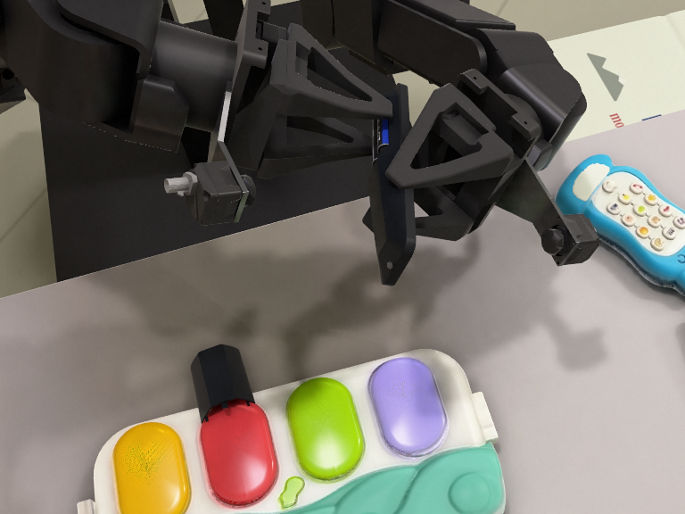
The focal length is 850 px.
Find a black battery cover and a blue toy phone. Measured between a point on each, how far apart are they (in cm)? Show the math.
Black battery cover: at (209, 374), depth ≈ 63.3 cm
Blue toy phone: at (608, 197), depth ≈ 71.9 cm
Gap across the image ≈ 34.1 cm
Depth gap = 71.9 - 63.3 = 8.6 cm
Straight-line distance = √(gap across the image² + depth gap²) = √(34.1² + 8.6²) = 35.2 cm
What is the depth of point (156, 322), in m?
0.683
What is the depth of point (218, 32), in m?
1.189
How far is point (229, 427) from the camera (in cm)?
60.6
